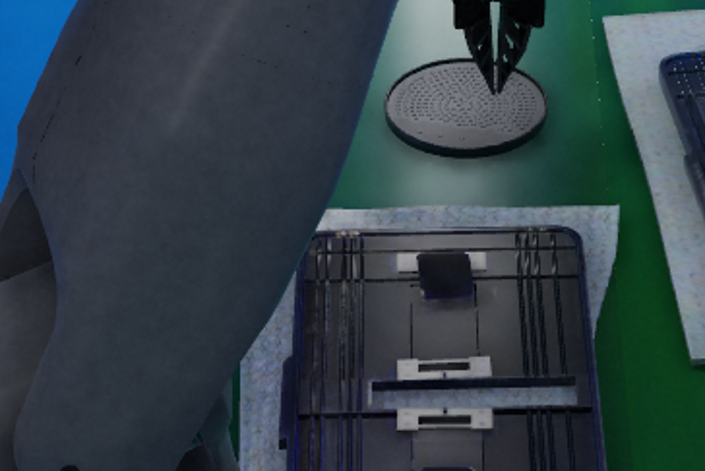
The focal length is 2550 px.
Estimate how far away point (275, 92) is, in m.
0.766
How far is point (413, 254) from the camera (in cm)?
143.7
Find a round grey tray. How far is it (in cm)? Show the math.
Pixel: (463, 105)
Endpoints: (383, 108), (548, 108)
Apparent span = 548 - 383 = 165 px
Actual span ≈ 10.1 cm
Depth = focal length × actual span / apparent span = 2550 × 10.1 / 165 = 156.1 cm
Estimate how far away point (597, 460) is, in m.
1.297
